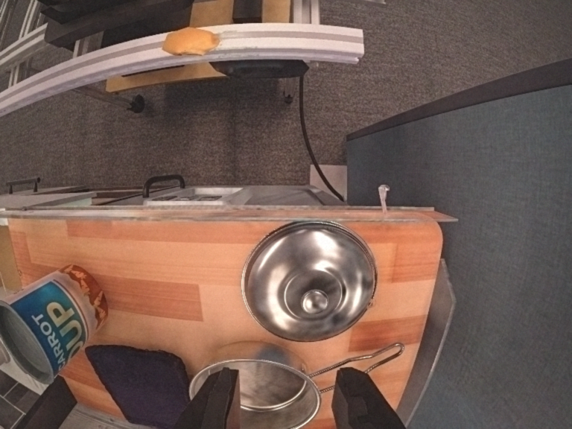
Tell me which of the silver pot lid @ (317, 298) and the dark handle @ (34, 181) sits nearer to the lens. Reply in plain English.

Of the silver pot lid @ (317, 298) and the dark handle @ (34, 181), nearest the camera position is the silver pot lid.

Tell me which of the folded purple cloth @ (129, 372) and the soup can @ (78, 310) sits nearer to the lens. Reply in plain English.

Of the folded purple cloth @ (129, 372) and the soup can @ (78, 310), nearest the camera position is the soup can.

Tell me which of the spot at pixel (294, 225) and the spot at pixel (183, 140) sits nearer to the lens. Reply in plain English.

Of the spot at pixel (294, 225) and the spot at pixel (183, 140), nearest the camera position is the spot at pixel (294, 225).

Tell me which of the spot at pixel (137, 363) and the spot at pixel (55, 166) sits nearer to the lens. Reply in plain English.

Of the spot at pixel (137, 363) and the spot at pixel (55, 166), nearest the camera position is the spot at pixel (137, 363).

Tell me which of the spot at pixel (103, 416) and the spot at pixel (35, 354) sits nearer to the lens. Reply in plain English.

Of the spot at pixel (103, 416) and the spot at pixel (35, 354), nearest the camera position is the spot at pixel (35, 354).

